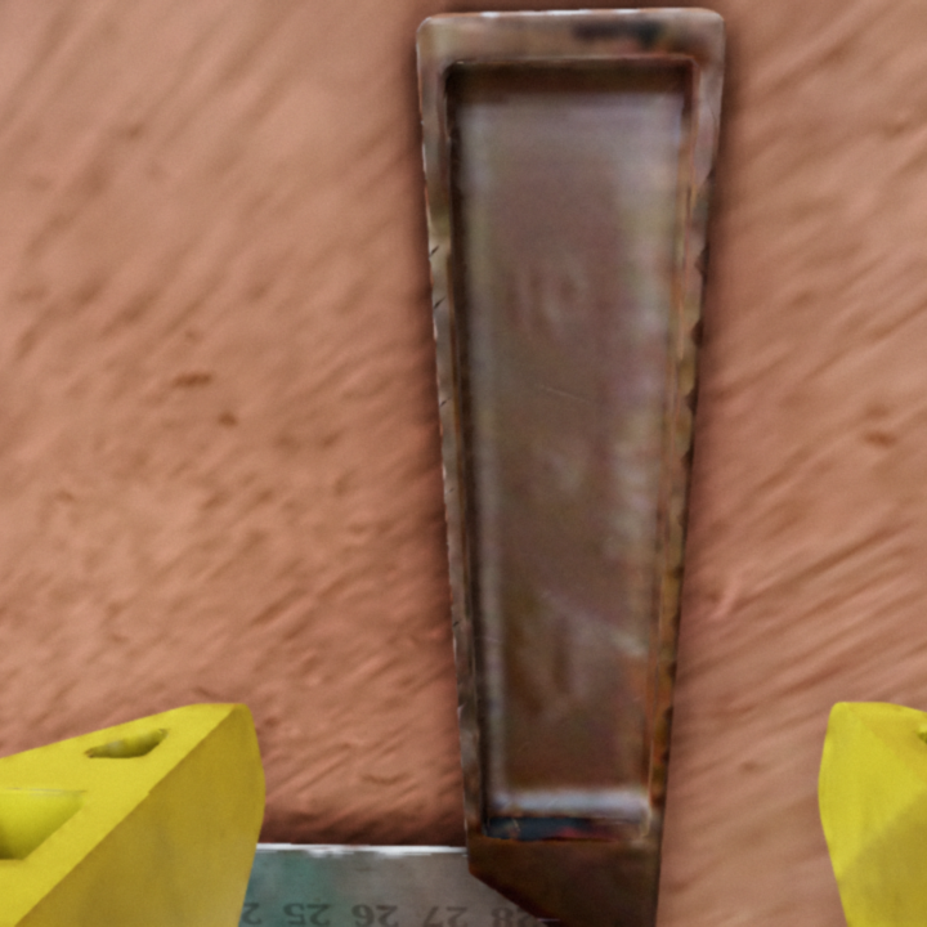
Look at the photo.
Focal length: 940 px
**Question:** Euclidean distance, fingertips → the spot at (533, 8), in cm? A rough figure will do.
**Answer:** roughly 7 centimeters

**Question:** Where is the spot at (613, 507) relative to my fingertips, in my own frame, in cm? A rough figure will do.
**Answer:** right 1 centimeter; up 2 centimeters; forward 2 centimeters

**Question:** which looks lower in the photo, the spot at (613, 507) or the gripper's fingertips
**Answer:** the gripper's fingertips

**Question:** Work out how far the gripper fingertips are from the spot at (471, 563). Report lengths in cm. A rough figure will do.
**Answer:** roughly 2 centimeters

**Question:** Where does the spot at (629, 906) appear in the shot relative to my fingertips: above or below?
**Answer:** below

